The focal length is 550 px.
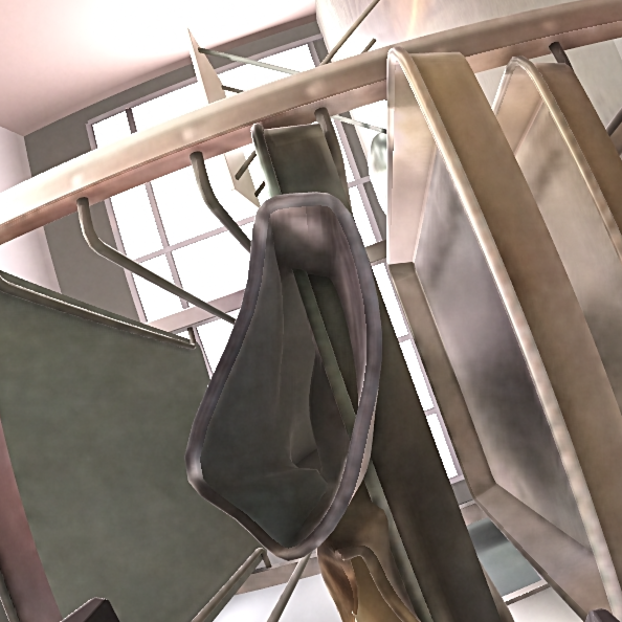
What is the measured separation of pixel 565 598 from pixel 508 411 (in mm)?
218

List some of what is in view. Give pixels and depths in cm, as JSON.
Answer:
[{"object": "baking tray", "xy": [529, 418], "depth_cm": 45.1}, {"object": "grey oven mitt", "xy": [237, 446], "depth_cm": 26.7}]

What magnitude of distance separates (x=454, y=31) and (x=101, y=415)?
0.46 meters

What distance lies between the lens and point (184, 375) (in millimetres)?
806

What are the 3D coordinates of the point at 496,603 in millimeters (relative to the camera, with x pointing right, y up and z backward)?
(119, -202, -327)

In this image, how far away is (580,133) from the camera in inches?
12.93

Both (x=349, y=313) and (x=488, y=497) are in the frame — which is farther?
(x=488, y=497)

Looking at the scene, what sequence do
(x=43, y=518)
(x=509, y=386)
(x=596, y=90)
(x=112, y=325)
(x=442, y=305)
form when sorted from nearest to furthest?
(x=43, y=518) < (x=509, y=386) < (x=112, y=325) < (x=442, y=305) < (x=596, y=90)

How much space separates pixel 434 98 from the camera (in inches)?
11.38

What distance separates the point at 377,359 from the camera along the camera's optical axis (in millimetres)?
250

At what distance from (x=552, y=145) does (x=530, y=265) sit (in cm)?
21.4

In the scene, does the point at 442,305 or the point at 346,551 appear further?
the point at 442,305

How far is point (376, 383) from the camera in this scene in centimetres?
24.8

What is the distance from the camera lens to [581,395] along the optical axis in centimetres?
25.7

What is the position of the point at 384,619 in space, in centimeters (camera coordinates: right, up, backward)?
(3.9, -18.5, -29.6)

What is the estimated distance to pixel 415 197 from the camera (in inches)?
22.25

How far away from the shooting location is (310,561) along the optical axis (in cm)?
79.7

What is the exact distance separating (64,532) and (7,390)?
11.6cm
